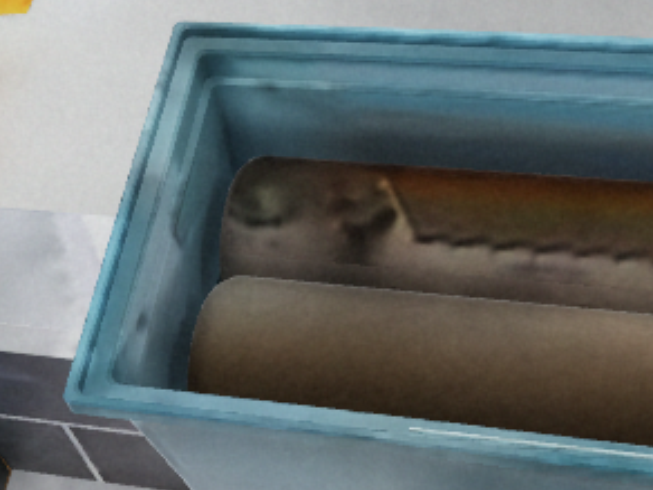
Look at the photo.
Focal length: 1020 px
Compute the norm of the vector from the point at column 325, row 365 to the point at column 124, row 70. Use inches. Roughly 45.1 inches.
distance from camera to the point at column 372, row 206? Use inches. Roughly 9.0 inches.
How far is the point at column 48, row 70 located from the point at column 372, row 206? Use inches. Roughly 45.7 inches.
